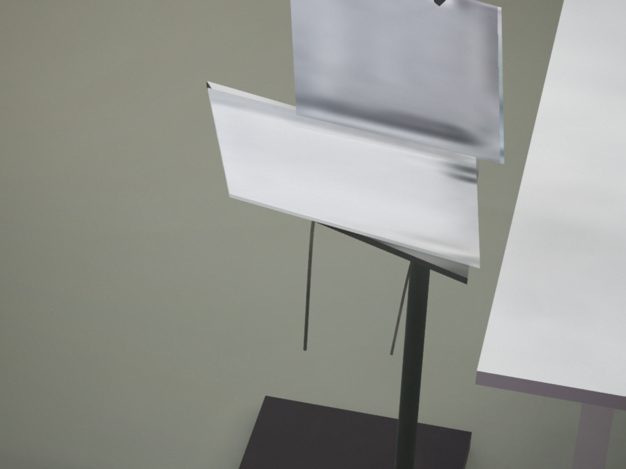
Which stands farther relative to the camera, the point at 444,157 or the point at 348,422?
the point at 348,422

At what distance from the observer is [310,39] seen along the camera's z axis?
3509 millimetres

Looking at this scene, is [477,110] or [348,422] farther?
[348,422]

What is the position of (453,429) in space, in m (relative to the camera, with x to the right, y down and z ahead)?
(0.259, 0.359, 4.227)

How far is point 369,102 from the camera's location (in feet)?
11.522

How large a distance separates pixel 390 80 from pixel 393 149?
0.108 metres

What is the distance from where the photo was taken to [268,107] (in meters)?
3.602

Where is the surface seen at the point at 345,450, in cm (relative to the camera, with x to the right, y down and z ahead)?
(5.9, 39.3, 416.4)

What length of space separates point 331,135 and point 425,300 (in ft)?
1.244

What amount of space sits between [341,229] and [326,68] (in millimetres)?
289

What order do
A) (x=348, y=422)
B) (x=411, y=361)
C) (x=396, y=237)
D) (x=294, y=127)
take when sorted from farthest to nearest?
(x=348, y=422) → (x=411, y=361) → (x=294, y=127) → (x=396, y=237)

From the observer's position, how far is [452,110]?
11.411 feet

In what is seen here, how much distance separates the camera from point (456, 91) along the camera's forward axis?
346.8 cm

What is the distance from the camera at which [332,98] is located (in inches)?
138.85

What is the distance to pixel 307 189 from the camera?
3.425m

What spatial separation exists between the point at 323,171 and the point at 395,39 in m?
0.228

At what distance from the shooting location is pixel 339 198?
341.0 cm

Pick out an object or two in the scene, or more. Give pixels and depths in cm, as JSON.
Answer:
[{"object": "screen stand", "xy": [417, 444], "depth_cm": 418.7}, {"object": "laptop", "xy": [375, 167], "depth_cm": 348.1}]
